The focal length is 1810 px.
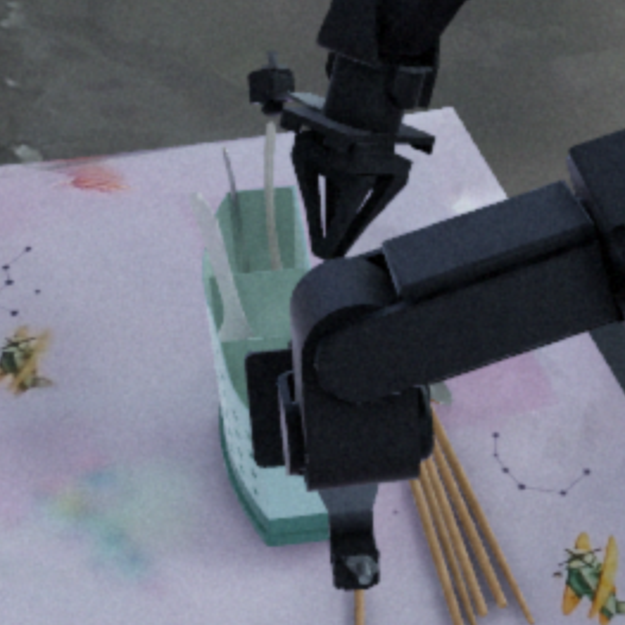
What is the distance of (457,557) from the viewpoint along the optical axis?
1.17 metres

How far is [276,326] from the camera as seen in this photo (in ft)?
4.01

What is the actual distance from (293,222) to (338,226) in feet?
0.15

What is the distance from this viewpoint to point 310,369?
88.8 centimetres

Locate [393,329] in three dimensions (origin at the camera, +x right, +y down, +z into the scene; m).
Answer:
(0.039, 0.008, 0.871)

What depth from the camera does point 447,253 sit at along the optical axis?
89.0 centimetres

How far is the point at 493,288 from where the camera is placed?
0.87 metres

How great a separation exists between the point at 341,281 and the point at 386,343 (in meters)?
0.05

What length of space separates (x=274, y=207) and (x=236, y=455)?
171 millimetres

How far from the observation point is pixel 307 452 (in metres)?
0.91

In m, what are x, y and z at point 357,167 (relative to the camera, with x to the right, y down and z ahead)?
(0.031, -0.099, 1.239)

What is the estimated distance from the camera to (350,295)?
885 millimetres

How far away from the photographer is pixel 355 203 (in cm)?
126.3

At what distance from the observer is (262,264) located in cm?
126.5

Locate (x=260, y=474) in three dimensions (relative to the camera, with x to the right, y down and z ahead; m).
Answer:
(-0.033, 0.101, 1.145)
